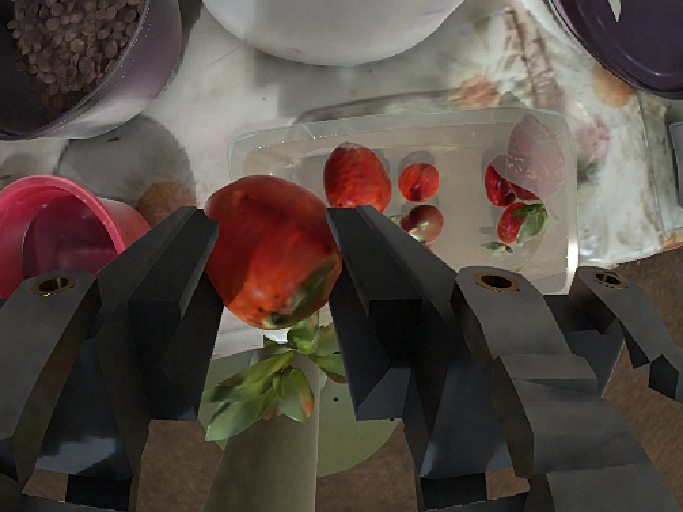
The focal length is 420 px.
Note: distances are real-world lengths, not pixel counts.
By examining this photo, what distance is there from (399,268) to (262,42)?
188 mm

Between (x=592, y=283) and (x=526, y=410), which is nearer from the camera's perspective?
(x=526, y=410)

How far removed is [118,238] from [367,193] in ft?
0.380

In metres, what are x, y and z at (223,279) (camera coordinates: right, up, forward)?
(-0.026, -0.005, 0.090)

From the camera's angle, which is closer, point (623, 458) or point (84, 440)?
point (623, 458)

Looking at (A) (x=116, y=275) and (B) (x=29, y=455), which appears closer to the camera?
(B) (x=29, y=455)

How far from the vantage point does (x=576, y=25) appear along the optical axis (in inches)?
8.69

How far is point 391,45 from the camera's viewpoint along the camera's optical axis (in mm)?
201

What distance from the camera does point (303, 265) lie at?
0.304ft

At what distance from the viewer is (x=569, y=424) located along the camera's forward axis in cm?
2.5

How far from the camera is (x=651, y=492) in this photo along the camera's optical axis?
0.018 meters

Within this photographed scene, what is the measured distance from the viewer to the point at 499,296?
4.5 cm

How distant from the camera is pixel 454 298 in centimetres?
4.9

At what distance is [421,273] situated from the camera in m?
0.063

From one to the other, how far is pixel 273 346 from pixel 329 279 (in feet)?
0.070

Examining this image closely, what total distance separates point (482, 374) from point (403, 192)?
0.181m

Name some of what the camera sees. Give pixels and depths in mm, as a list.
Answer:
- strawberry (268, 276): 89 mm

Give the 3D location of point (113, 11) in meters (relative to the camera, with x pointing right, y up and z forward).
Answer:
(-0.136, 0.157, 0.202)
